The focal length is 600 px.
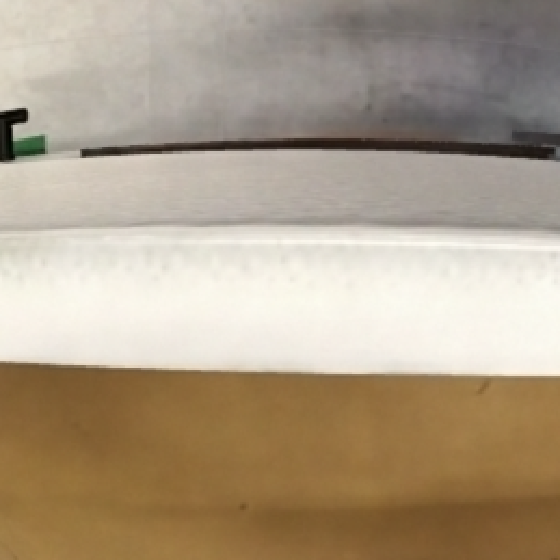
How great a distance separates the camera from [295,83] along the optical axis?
57.9 centimetres

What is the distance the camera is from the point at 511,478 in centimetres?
13.4

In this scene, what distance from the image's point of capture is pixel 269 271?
0.154 feet

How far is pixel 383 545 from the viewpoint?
14.7 centimetres

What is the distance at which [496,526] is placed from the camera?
143mm

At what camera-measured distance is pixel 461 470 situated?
134mm

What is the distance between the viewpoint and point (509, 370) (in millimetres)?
47

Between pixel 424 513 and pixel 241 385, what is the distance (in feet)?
0.193

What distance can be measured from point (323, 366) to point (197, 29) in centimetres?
59.7

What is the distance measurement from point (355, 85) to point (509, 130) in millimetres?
161

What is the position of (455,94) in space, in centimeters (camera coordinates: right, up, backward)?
(17.2, 18.8, -56.2)

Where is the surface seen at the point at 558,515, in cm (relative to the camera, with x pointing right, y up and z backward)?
(7.4, -6.3, -13.9)

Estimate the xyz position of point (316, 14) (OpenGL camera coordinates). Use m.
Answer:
(0.033, 0.266, -0.558)

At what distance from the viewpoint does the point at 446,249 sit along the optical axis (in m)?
0.045

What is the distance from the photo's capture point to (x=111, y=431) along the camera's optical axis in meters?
0.138
